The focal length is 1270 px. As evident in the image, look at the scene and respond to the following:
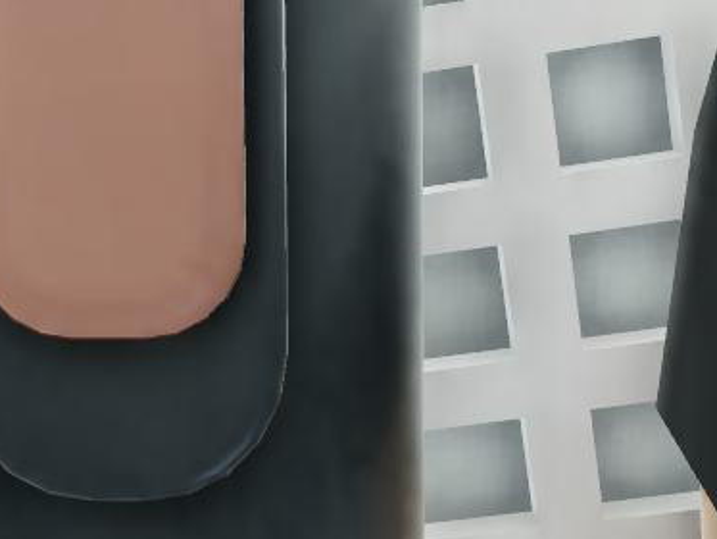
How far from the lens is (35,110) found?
0.047m

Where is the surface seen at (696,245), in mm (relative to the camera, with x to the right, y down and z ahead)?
(19, -1, 74)

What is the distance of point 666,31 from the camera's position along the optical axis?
0.096 metres

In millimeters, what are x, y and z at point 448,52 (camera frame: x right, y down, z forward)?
(7, -16, 96)

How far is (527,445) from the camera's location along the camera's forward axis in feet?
0.338

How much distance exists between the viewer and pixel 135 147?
4.7 centimetres

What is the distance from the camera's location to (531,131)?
3.83 inches

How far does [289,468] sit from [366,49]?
18mm

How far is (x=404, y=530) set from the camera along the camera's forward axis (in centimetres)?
6.1

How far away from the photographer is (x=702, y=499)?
97 mm

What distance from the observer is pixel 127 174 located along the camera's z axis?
47 millimetres

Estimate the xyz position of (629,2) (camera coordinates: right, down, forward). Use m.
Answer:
(0.020, -0.020, 0.095)

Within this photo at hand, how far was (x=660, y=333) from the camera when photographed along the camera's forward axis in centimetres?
10.2

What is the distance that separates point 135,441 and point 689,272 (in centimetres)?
3.8
